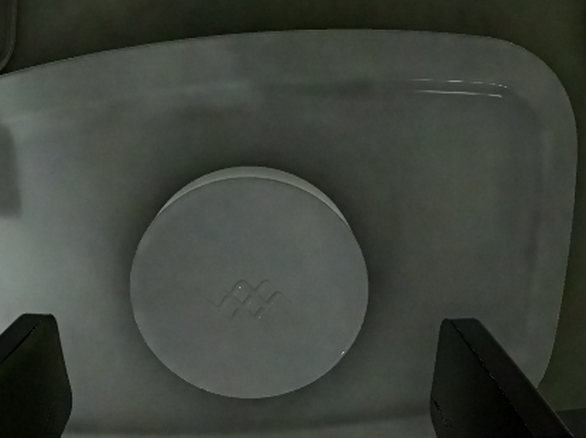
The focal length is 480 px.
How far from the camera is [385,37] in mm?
94

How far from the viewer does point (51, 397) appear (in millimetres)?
72

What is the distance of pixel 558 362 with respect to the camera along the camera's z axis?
153mm

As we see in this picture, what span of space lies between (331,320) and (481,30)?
9.3cm

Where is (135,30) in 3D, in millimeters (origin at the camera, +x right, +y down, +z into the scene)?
(-42, -53, 120)

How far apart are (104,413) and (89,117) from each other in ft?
0.253

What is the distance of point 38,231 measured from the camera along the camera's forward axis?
0.102 metres

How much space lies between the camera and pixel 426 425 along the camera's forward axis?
0.389ft

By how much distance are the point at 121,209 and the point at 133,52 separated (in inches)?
1.36

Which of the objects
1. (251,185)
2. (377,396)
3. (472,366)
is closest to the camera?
(472,366)

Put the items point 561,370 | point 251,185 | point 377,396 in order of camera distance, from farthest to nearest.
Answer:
point 561,370 → point 377,396 → point 251,185

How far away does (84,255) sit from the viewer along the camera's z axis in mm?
104

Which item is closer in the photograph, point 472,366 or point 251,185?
point 472,366

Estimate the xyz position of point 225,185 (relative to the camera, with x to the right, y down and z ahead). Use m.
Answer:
(-0.013, -0.006, 0.089)

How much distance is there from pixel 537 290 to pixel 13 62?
0.157 m

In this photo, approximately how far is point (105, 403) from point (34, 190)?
2.32 inches

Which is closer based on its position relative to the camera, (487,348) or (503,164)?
(487,348)

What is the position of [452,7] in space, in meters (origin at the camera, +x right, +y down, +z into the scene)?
(0.045, -0.061, 0.123)

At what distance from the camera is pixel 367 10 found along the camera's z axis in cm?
12.3

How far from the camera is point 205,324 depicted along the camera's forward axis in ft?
0.312

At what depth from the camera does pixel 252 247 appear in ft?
0.301

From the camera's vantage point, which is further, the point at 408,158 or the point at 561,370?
the point at 561,370

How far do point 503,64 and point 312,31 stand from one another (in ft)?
0.140
